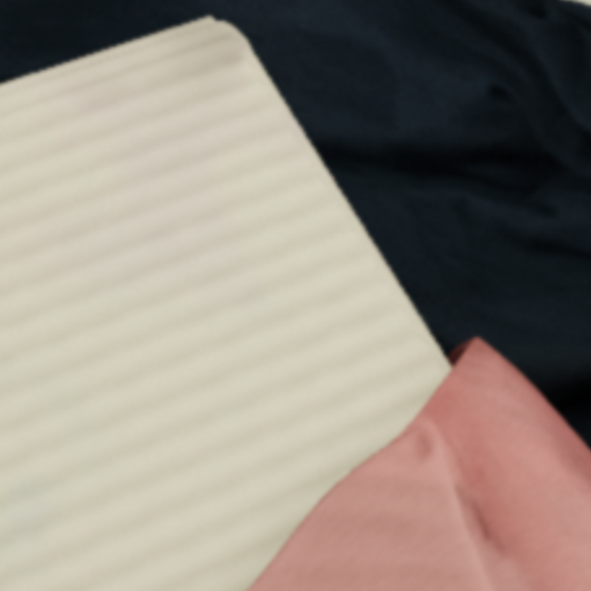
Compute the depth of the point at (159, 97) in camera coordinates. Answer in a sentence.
It's 33.4 centimetres away.

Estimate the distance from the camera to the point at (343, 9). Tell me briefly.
About 61.1 centimetres.

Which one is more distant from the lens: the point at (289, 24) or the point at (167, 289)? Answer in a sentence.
The point at (289, 24) sits farther back.

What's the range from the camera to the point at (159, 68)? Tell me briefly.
Estimated at 33.8 centimetres.

